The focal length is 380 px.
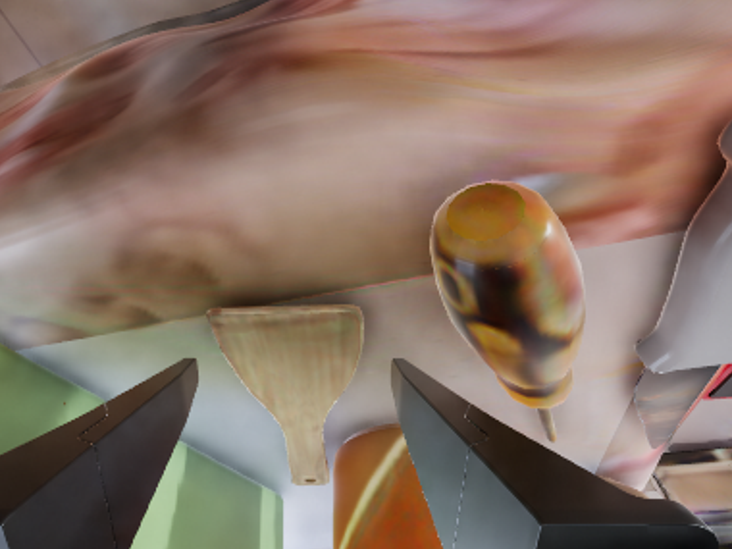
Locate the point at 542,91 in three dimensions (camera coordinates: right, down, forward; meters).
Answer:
(0.047, -0.053, 0.105)

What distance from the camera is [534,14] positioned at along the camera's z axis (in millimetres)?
153

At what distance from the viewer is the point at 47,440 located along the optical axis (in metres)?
0.078

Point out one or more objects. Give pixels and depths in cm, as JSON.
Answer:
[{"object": "yellow black screwdriver", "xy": [505, 241], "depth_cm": 7.9}, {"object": "light wooden spatula", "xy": [313, 341], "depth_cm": 14.4}]

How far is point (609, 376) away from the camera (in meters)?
0.199

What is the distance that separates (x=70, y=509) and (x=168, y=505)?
15.1cm

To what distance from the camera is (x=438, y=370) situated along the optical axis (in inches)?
7.19

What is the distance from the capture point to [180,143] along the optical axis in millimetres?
88

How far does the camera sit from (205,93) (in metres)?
0.098

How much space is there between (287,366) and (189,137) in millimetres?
101

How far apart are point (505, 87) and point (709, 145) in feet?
0.164

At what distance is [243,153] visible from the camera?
88mm

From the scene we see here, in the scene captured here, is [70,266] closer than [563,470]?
No

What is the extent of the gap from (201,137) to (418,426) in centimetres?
9.8

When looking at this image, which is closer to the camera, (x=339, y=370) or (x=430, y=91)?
(x=430, y=91)

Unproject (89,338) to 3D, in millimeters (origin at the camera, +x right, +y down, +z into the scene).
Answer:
(-111, 23, 140)

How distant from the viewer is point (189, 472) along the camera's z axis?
22.1 centimetres

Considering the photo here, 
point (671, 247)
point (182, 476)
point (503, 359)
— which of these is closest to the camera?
point (503, 359)
